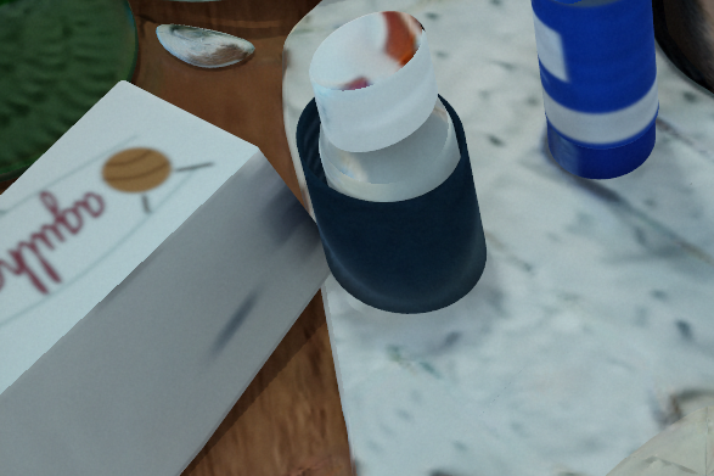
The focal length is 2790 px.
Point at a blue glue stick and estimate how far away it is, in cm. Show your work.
Pixel: (600, 104)
Edges: (538, 62), (655, 54)
Span in the image = √((655 − 538)² + (62 − 54)²) = 117 px
Real span ≈ 2.6 cm
Distance from the camera = focal length × real span / span in the image = 2790 × 2.6 / 117 = 62.0 cm
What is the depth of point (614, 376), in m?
0.609
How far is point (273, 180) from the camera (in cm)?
61.9
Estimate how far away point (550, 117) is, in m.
0.639
